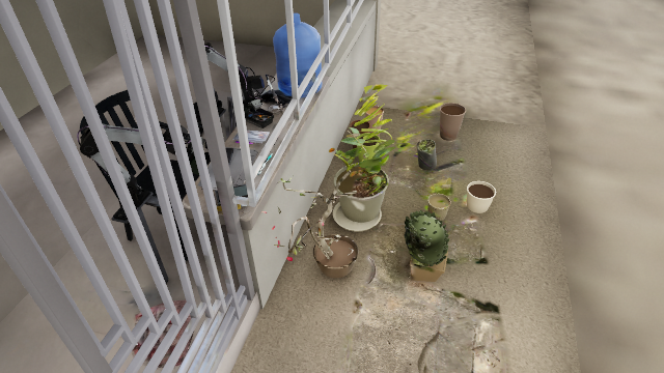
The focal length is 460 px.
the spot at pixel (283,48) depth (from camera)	8.8 ft
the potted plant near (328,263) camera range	8.7 ft
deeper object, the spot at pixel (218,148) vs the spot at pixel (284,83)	the spot at pixel (284,83)
